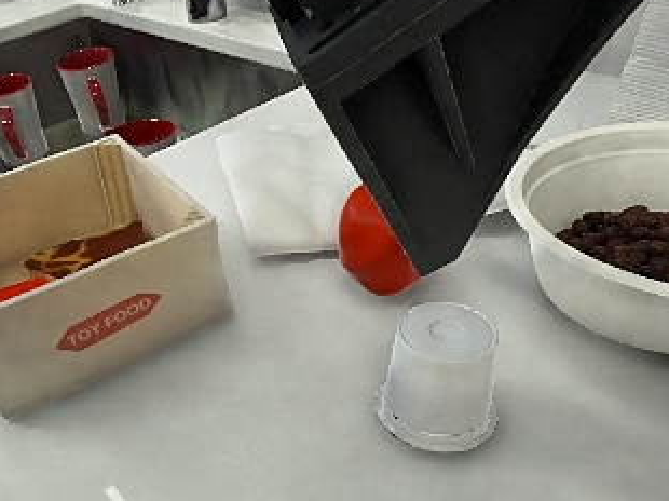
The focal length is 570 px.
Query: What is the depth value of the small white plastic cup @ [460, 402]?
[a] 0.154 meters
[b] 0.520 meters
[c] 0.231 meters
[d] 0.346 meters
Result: c
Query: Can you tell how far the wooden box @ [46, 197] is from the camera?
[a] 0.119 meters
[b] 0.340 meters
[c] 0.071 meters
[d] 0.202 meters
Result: b
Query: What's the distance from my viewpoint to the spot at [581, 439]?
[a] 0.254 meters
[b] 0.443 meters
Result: a
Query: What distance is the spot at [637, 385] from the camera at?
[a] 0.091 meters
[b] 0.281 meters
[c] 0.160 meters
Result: b
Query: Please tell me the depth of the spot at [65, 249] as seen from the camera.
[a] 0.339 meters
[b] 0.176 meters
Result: a
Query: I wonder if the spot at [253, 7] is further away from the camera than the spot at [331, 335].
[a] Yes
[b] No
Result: a
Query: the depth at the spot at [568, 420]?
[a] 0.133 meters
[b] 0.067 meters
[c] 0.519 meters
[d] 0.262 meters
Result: d
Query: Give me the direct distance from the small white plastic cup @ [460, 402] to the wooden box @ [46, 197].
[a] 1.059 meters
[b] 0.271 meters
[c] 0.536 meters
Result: b
